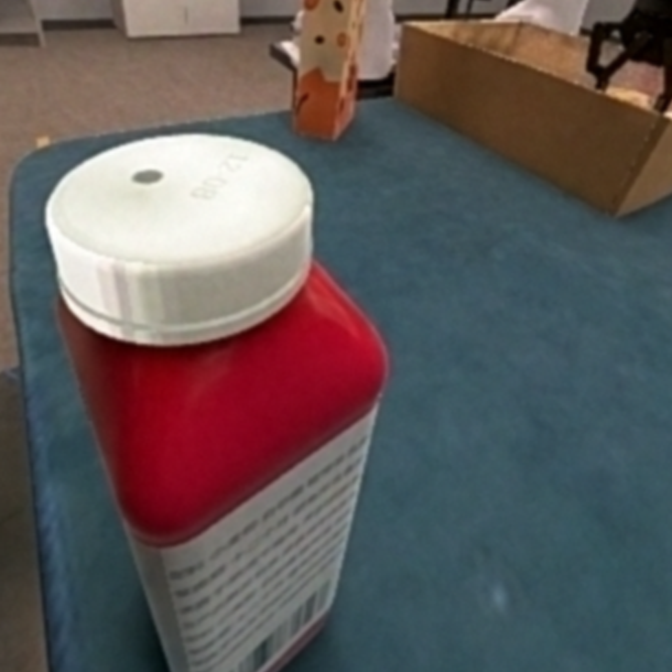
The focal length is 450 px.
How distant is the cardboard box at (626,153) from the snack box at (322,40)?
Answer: Approx. 0.318 m
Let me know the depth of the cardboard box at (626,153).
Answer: Approx. 0.371 m
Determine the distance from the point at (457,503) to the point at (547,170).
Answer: Approx. 0.373 m
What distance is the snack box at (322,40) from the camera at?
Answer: Approx. 0.394 m
